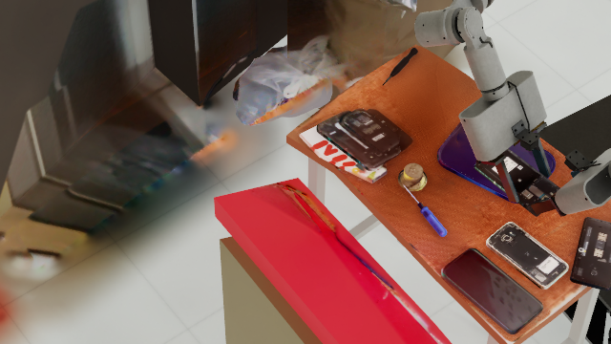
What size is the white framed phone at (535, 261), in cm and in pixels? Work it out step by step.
Real size ≈ 14.2 cm
Edges: (496, 231), (558, 279)
Apparent size = √((558 − 496)² + (279 − 231)²) = 78 px
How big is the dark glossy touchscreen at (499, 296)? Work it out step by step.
Real size ≈ 17.5 cm
Edges: (455, 258), (529, 322)
Apparent size = √((529 − 455)² + (322 − 258)²) = 98 px
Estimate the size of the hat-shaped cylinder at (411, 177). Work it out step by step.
Real size ≈ 5.2 cm
Edges: (398, 177), (426, 177)
Apparent size = 426 − 398 = 28 px
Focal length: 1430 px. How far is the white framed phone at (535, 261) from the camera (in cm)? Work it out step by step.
Depth = focal length × real size ÷ apparent size = 1430 × 14.2 ÷ 78 = 260.3 cm
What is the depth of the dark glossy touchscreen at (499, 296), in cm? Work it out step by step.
Depth = focal length × real size ÷ apparent size = 1430 × 17.5 ÷ 98 = 255.4 cm
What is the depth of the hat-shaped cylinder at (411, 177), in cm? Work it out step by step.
Depth = focal length × real size ÷ apparent size = 1430 × 5.2 ÷ 28 = 265.6 cm
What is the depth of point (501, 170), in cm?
247.3
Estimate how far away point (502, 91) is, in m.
2.426
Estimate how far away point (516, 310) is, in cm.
244.3
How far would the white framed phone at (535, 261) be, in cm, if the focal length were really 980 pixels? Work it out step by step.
Depth = focal length × real size ÷ apparent size = 980 × 14.2 ÷ 78 = 178.4 cm
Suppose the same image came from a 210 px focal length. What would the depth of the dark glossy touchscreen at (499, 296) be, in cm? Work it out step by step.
Depth = focal length × real size ÷ apparent size = 210 × 17.5 ÷ 98 = 37.5 cm
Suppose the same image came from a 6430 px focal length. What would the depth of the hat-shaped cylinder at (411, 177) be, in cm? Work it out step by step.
Depth = focal length × real size ÷ apparent size = 6430 × 5.2 ÷ 28 = 1194.1 cm
